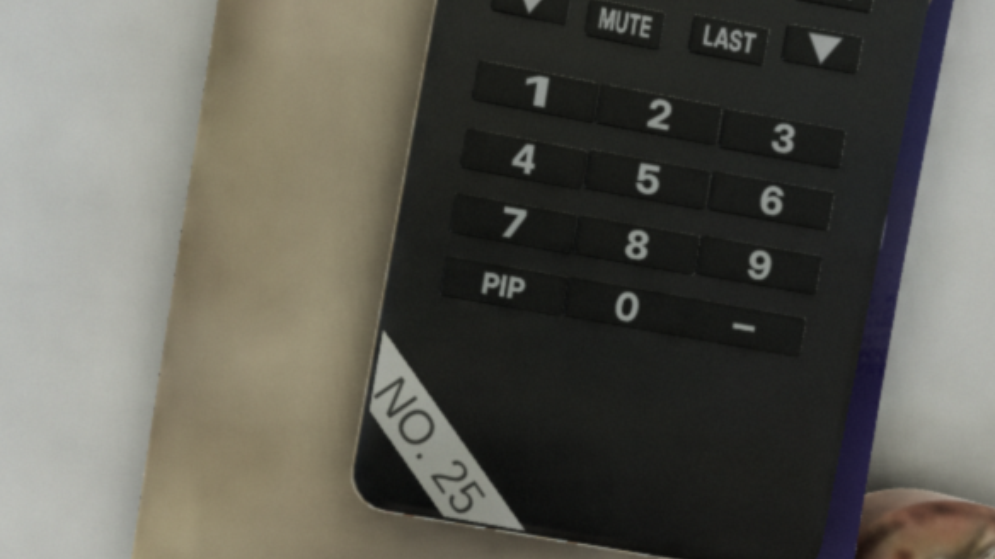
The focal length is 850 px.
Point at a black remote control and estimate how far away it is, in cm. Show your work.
Position in the image: (667, 57)
Endpoints: (409, 147), (882, 233)
Apparent size = √((882 - 409)² + (233 - 147)²) = 481 px
Real size ≈ 5.5 cm
Depth = focal length · real size / apparent size = 850 · 5.5 / 481 = 9.7 cm
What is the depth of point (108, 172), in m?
0.147
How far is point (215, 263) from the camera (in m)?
0.120
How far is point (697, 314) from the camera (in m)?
0.097
